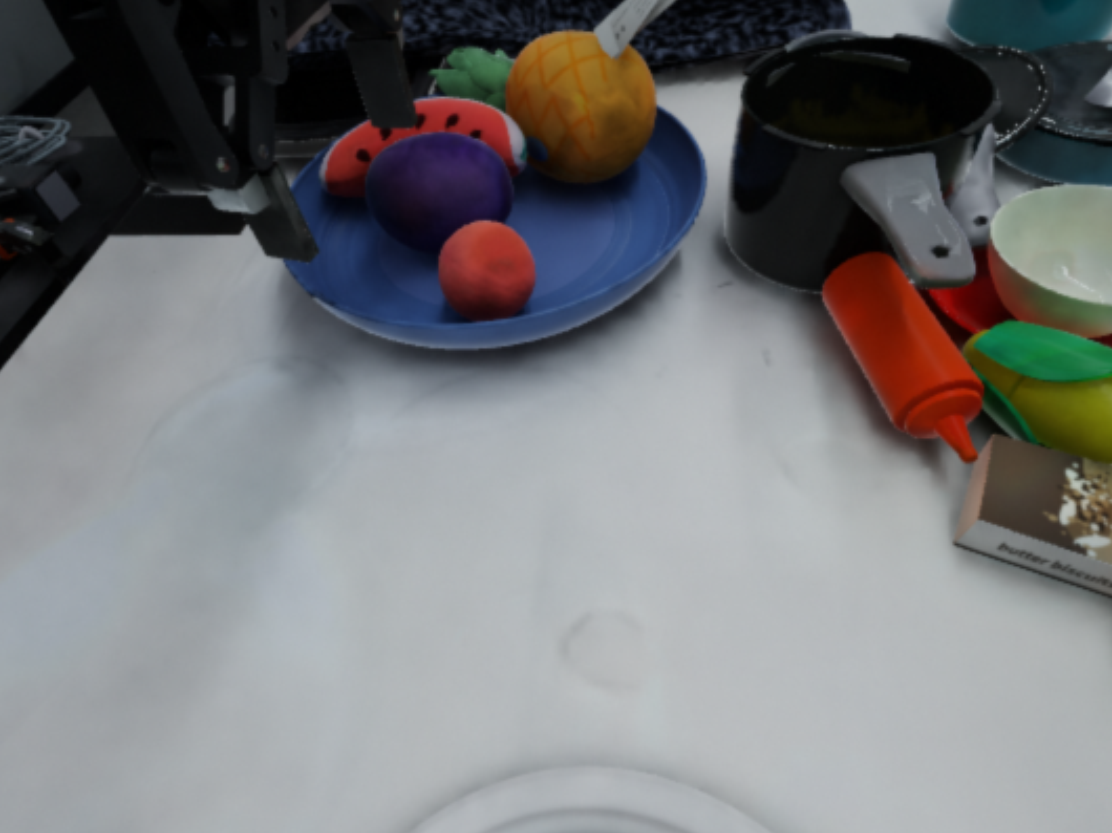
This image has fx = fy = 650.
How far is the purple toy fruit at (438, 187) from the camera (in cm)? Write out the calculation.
Physical size ~ 8.1 cm
Opposite edges: (373, 218), (501, 158)
Apparent size = sqrt((501 - 373)**2 + (218 - 158)**2) = 141 px
Distance = focal length * physical size / apparent size = 650 * 8.1 / 141 = 37.3 cm
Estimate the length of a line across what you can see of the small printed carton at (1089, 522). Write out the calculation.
Physical size ~ 4.9 cm
Opposite edges: (1069, 582), (1109, 463)
Apparent size = sqrt((1109 - 1069)**2 + (582 - 463)**2) = 126 px
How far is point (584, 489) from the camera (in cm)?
28.9
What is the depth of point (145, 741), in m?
0.246
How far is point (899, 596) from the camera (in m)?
0.244
